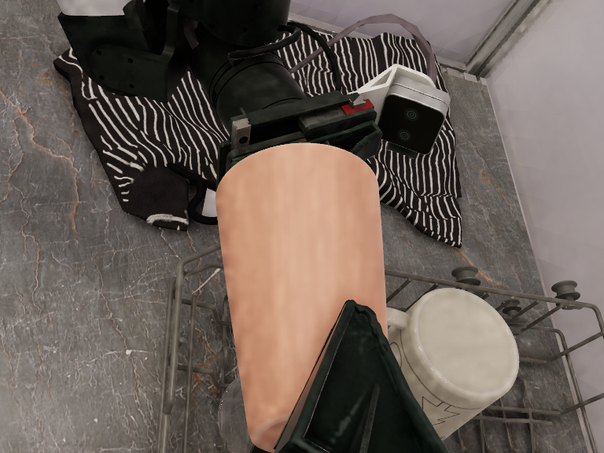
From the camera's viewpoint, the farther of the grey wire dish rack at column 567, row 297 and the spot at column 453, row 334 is the grey wire dish rack at column 567, row 297.
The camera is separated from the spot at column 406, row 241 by 75 centimetres.
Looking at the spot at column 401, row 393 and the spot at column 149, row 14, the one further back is the spot at column 149, row 14.
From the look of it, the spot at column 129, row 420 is 54 centimetres from the camera.
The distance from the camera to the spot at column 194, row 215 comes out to 65 centimetres.
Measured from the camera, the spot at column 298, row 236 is 30 centimetres away.
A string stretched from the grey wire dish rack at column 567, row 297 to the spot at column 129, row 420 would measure 44 centimetres.
